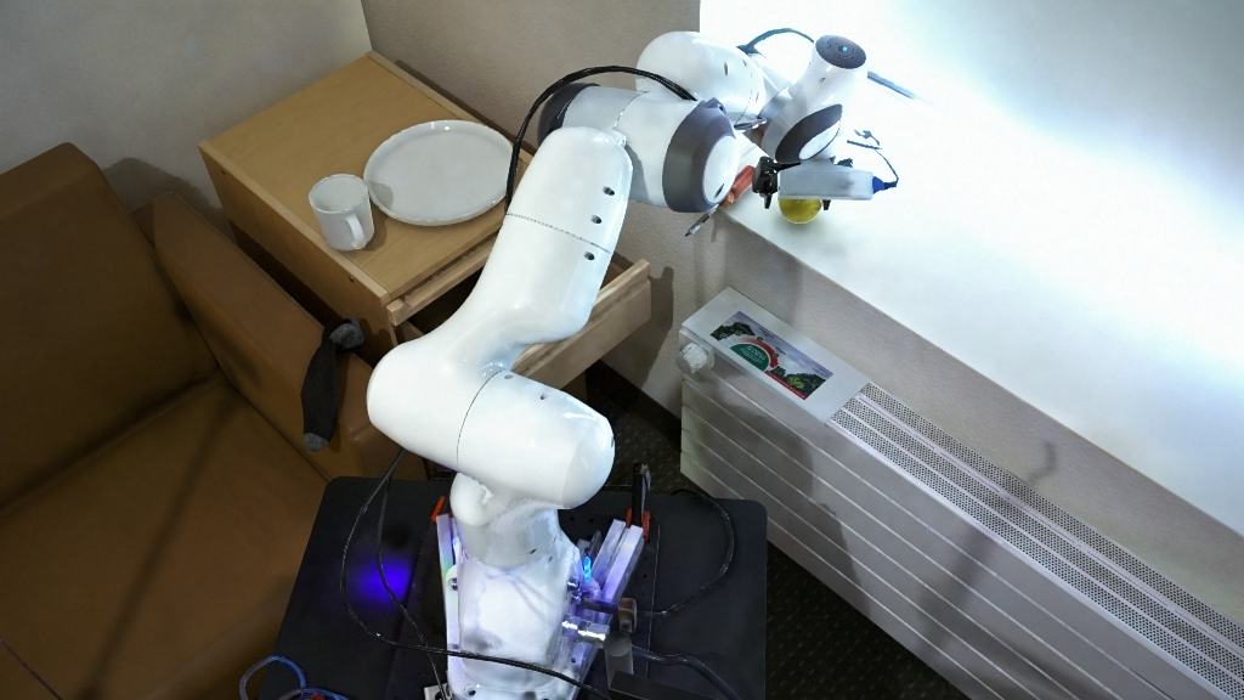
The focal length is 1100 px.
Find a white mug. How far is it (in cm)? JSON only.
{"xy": [337, 220], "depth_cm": 173.8}
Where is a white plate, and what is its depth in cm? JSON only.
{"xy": [440, 190], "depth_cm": 188.7}
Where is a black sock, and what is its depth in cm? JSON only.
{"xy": [322, 425], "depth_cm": 161.8}
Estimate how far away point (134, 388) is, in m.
1.921
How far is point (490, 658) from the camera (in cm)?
118.1
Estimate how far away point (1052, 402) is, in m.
1.512
